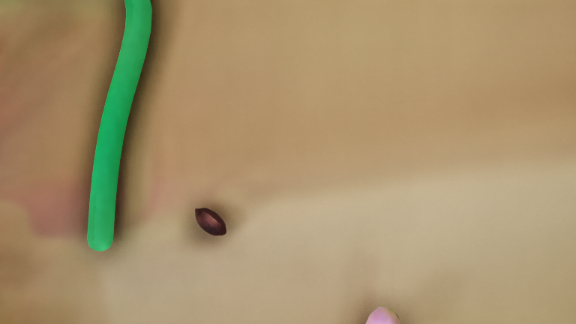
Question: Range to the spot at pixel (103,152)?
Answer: ~15.6 cm

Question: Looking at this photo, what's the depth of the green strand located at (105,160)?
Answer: ~15.6 cm

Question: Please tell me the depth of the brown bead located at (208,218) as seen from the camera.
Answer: ~15.7 cm

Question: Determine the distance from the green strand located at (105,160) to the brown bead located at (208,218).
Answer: ~2.7 cm

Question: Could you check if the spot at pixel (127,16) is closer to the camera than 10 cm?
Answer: no

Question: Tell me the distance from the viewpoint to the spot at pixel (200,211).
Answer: ~15.8 cm

